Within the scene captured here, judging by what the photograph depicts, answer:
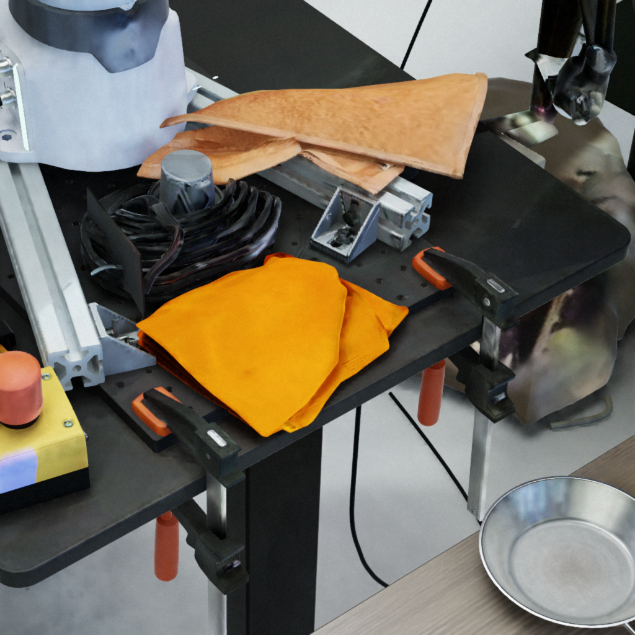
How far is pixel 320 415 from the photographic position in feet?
4.039

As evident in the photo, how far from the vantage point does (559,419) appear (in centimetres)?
225.1

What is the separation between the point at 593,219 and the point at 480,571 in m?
0.363

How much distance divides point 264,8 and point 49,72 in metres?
0.387

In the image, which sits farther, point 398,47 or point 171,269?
point 398,47

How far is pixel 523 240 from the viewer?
1.382 metres

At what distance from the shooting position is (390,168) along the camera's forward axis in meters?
1.355

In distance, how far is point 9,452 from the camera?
3.667 feet

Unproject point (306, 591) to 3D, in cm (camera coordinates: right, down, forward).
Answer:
(-1.0, 24.8, 151.9)

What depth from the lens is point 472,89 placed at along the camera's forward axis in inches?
55.34

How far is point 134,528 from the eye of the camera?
3.809 feet

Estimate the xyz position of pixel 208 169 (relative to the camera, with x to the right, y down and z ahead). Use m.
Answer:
(-0.085, -0.115, 1.306)

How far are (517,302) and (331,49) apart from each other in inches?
15.16

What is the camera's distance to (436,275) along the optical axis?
131.4 centimetres

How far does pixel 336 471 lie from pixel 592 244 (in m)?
0.855

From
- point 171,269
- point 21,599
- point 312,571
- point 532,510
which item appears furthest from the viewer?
point 21,599

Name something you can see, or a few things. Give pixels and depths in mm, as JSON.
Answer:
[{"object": "orange cloth", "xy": [273, 313], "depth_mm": 1261}, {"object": "black orange clamp", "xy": [215, 565], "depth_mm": 1205}, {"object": "light orange towel", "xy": [364, 141], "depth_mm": 1364}, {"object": "silver metal pan", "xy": [559, 524], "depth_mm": 1215}]

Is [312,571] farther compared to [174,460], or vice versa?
[312,571]
